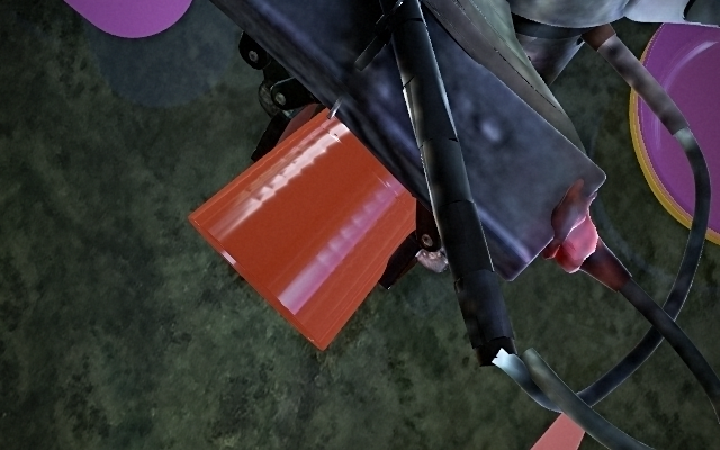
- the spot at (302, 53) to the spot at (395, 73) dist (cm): 2.7
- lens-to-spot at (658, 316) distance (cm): 40.6
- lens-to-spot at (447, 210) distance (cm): 36.9
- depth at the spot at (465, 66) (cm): 41.3
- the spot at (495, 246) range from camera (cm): 40.4
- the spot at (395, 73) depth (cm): 40.9
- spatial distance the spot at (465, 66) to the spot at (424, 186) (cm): 3.6
